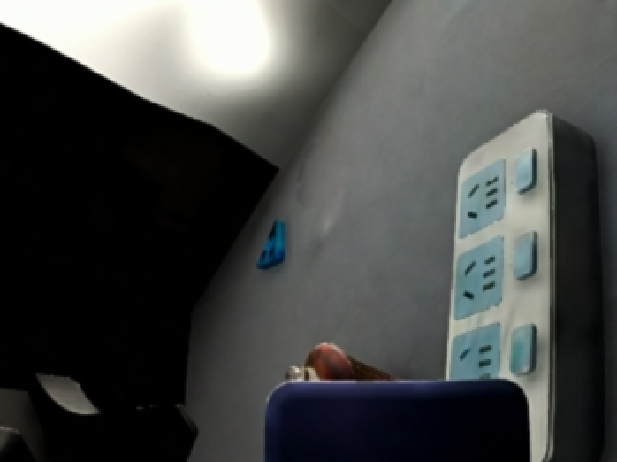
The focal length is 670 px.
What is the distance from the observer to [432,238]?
16.12 inches

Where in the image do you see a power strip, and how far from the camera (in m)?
(540, 211), 0.273 m

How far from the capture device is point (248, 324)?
26.62 inches

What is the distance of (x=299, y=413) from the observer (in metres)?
0.146

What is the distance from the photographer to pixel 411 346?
1.286 feet

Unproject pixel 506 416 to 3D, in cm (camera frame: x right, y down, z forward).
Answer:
(4.3, 4.2, 14.0)

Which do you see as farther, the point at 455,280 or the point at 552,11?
the point at 552,11

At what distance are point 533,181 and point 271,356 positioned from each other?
363 millimetres

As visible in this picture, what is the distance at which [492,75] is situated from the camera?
40.4 centimetres

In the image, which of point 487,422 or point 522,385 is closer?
point 487,422

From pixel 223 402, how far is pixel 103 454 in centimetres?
46.5

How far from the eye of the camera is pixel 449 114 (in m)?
0.439

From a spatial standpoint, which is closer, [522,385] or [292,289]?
[522,385]

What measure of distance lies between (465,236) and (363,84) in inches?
12.51

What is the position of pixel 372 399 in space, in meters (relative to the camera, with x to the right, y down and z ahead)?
(0.014, 0.037, 0.146)

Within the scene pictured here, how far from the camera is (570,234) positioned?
0.871ft

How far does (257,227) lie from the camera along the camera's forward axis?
0.755m

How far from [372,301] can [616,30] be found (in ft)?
0.787
